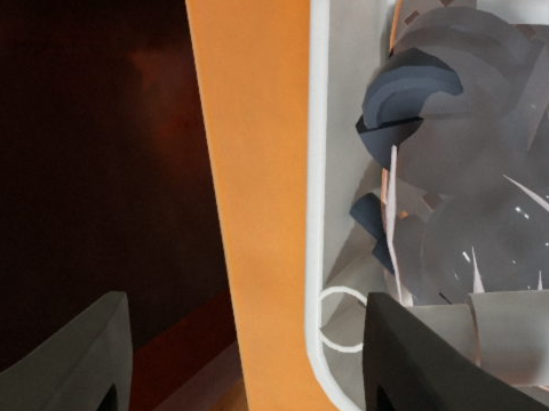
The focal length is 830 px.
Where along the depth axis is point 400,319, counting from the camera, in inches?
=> About 4.4 inches
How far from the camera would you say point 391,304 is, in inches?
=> About 4.7 inches
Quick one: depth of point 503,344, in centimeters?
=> About 18.0 centimeters
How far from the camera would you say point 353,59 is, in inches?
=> About 9.8 inches
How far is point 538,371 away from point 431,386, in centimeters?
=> About 10.3 centimeters
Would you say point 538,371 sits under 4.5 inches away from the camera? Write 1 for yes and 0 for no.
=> 0
